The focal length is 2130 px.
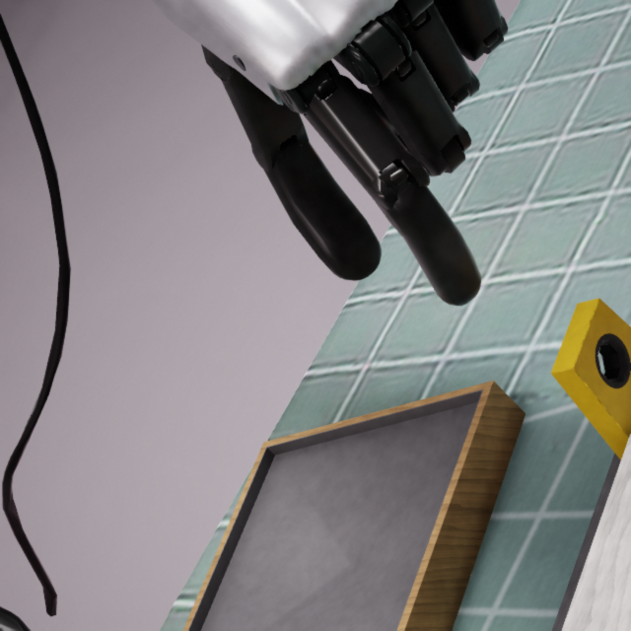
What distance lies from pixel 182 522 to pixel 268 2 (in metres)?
1.824

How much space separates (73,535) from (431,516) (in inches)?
72.98

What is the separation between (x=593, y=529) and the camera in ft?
2.252

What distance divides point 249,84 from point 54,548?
76.60 inches

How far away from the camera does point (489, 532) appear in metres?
0.740

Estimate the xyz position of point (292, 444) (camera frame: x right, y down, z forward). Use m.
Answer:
(-0.009, 0.050, 0.832)

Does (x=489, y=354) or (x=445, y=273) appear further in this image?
(x=489, y=354)

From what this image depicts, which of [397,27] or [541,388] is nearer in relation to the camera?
[397,27]

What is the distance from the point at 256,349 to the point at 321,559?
5.830 feet

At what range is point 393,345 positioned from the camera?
868mm

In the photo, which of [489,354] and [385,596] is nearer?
[385,596]

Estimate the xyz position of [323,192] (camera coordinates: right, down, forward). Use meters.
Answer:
(0.003, -0.040, 0.702)

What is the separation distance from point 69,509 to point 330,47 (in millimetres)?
2049

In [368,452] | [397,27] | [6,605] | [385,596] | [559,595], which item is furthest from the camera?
[6,605]

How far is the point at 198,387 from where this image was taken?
2.598 m

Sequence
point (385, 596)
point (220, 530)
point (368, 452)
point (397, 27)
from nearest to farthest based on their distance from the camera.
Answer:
point (397, 27)
point (385, 596)
point (368, 452)
point (220, 530)

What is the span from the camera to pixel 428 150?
63.6 cm

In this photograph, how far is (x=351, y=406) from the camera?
85.8cm

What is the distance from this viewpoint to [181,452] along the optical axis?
2518mm

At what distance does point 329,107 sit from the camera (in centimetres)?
61.6

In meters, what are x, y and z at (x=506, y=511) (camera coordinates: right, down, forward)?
(0.066, 0.068, 0.742)

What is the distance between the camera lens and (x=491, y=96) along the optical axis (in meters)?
0.955

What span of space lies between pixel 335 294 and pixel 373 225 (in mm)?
109
